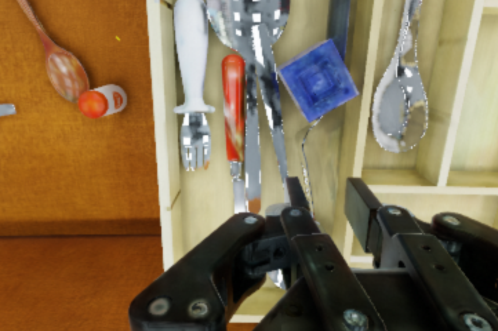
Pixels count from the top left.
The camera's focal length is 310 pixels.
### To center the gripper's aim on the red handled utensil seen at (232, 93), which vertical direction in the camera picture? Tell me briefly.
The gripper should go up.

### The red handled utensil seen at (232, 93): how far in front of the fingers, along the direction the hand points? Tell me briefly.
8.8 cm along the approach axis.

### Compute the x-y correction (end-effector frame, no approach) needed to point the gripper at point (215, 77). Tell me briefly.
Adjust 6.8 cm to the left and 5.5 cm up.

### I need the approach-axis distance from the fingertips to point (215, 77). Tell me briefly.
9.8 cm or so.

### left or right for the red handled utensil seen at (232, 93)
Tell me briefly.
left

